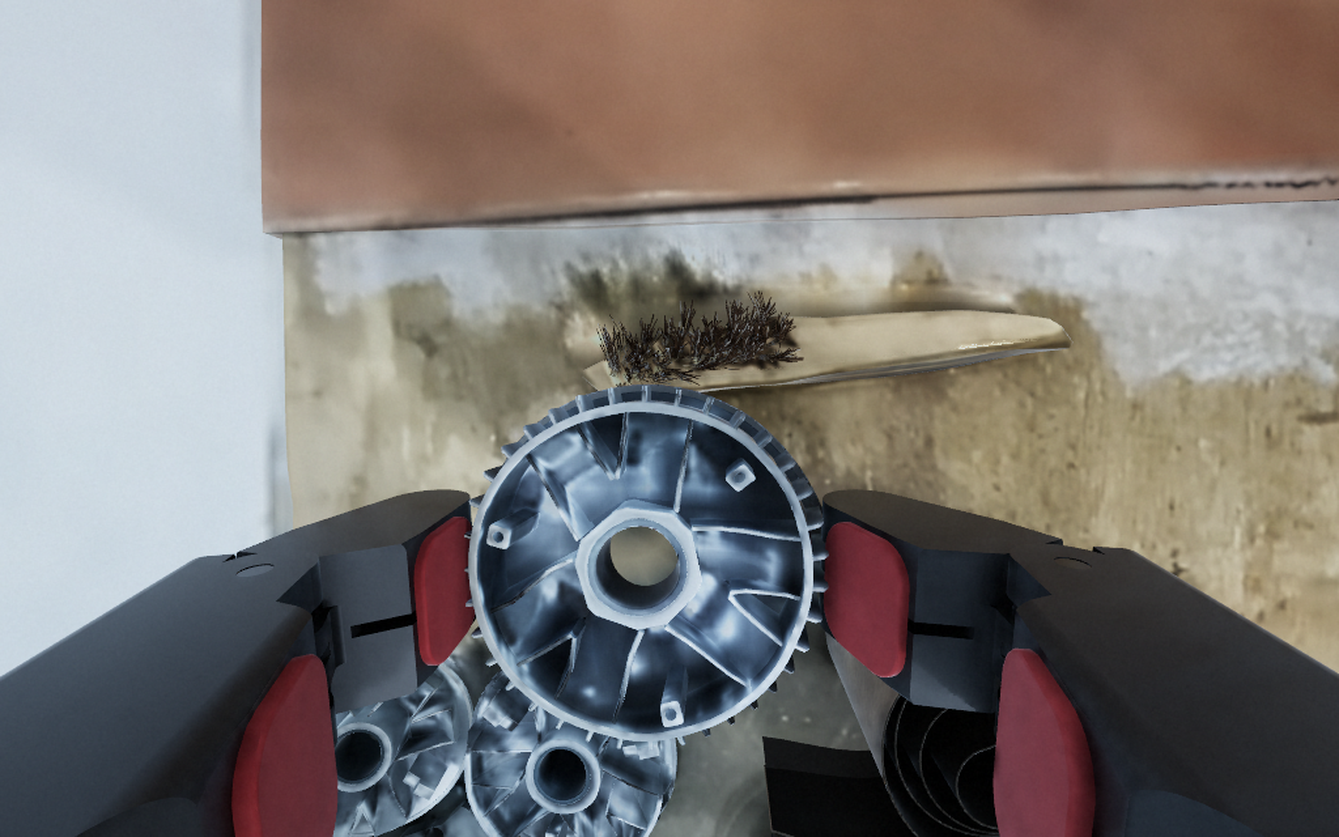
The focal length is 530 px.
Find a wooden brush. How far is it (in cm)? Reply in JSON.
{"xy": [762, 341], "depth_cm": 23.0}
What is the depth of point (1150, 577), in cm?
9.9
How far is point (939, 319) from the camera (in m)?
0.237
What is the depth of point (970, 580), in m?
0.116
